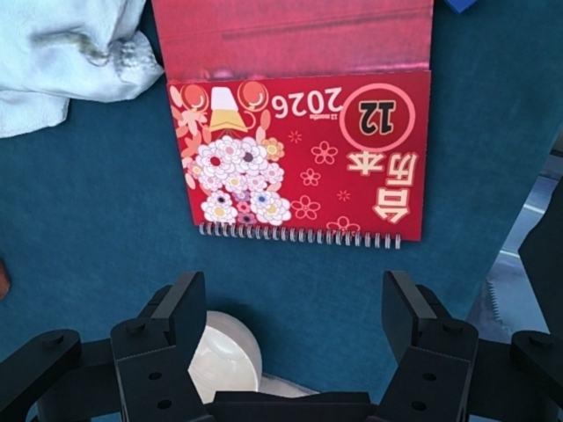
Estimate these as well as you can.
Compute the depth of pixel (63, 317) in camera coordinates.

22.1 in

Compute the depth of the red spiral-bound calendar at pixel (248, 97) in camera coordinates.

13.9 in

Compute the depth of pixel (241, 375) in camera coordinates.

18.6 in

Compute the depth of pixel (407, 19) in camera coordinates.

11.6 in

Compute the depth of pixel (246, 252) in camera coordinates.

17.0 in

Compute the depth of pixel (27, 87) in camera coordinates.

14.9 in

